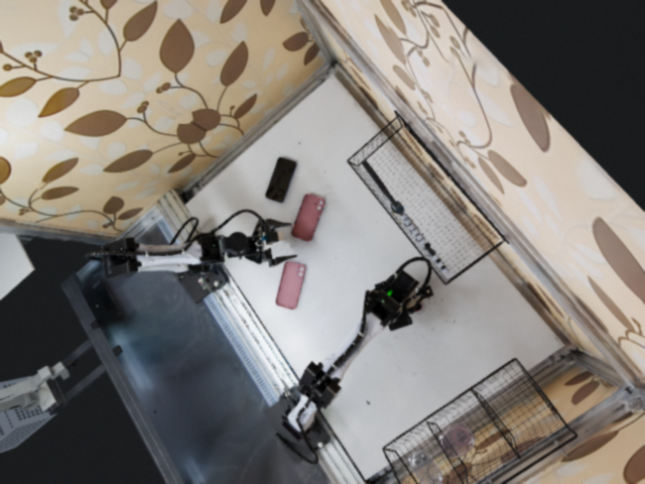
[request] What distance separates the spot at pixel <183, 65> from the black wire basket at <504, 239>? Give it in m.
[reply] Approximately 0.91 metres
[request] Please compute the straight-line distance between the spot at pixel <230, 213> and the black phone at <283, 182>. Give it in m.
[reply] Approximately 0.22 metres
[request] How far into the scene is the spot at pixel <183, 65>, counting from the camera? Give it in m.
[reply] Approximately 1.19 metres
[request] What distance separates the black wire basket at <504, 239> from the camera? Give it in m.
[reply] Approximately 0.88 metres
